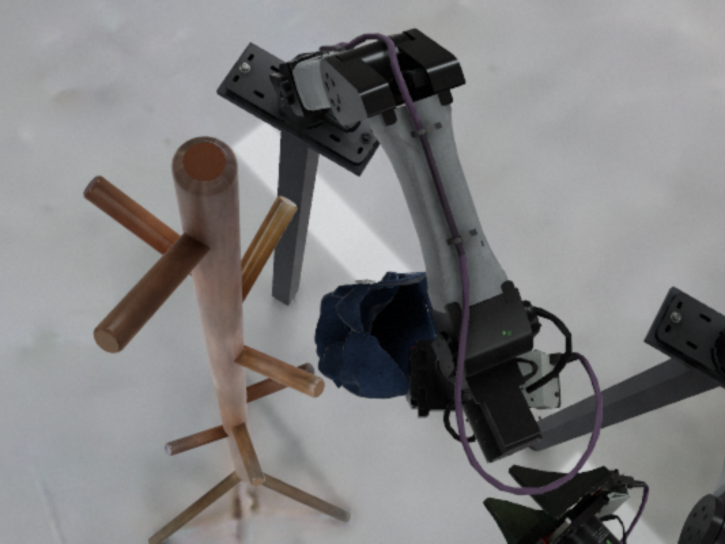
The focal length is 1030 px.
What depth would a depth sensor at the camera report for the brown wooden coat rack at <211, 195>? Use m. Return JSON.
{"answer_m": 0.50}

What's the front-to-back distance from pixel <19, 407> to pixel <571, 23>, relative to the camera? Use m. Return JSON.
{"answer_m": 0.37}

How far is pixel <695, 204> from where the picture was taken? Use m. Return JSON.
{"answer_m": 2.38}

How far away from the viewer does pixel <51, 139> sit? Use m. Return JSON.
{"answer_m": 2.27}

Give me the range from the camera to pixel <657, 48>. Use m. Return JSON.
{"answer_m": 2.48}

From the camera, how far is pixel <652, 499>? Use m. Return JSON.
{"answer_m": 2.19}

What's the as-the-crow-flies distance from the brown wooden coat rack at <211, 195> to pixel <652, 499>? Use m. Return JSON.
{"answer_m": 1.91}

